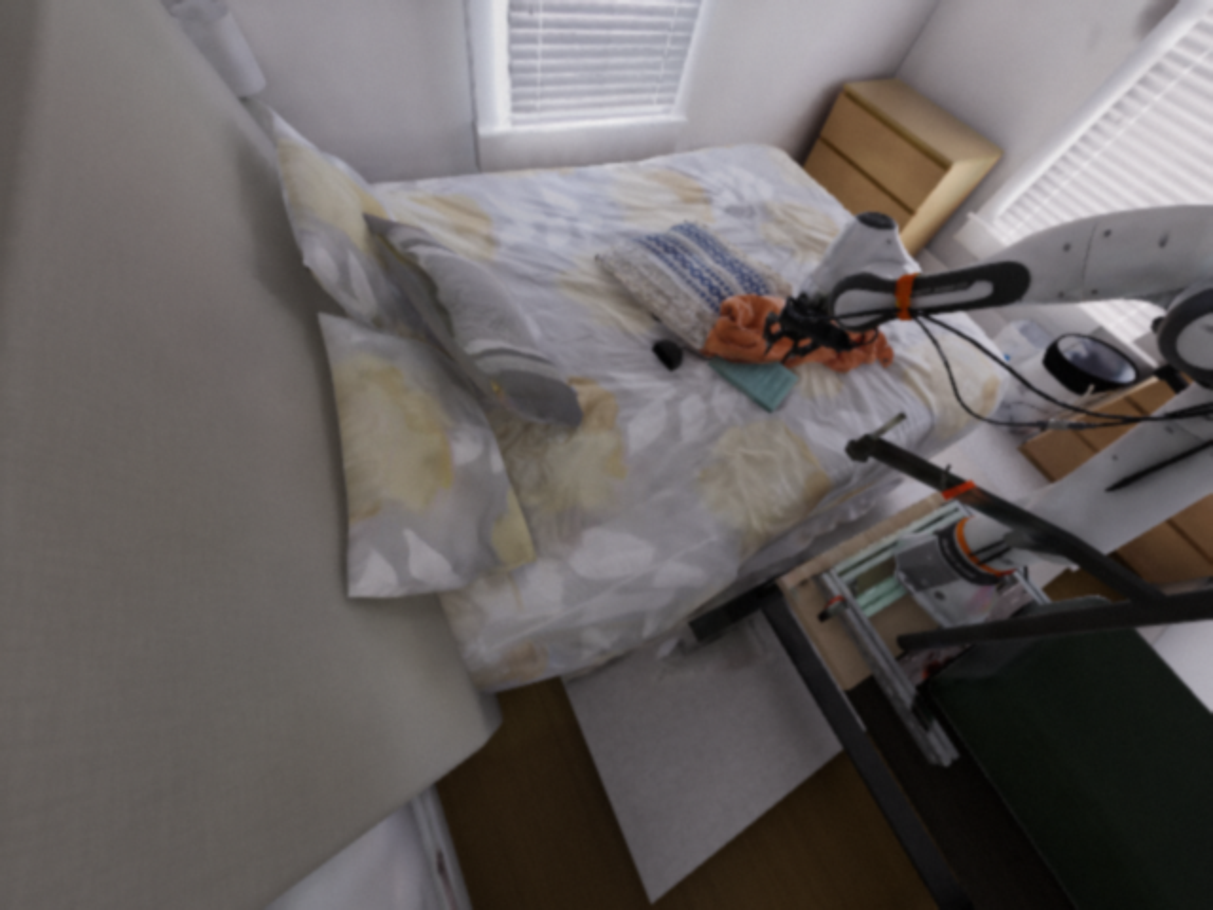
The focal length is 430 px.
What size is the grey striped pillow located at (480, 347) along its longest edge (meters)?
About 0.612 m.

